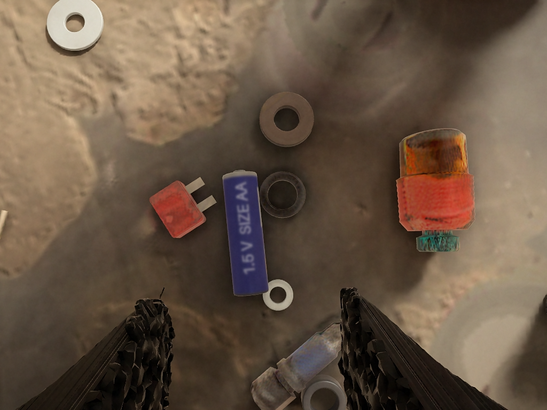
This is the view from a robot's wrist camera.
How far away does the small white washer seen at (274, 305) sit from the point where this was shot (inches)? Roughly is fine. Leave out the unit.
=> 8
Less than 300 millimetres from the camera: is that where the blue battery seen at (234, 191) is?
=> yes
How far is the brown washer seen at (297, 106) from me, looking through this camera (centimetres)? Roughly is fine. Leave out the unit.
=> 20
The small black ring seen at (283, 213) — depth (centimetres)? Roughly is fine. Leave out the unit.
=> 20
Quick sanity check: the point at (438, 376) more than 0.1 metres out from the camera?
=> no
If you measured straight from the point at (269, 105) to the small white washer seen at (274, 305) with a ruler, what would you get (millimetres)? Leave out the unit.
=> 88
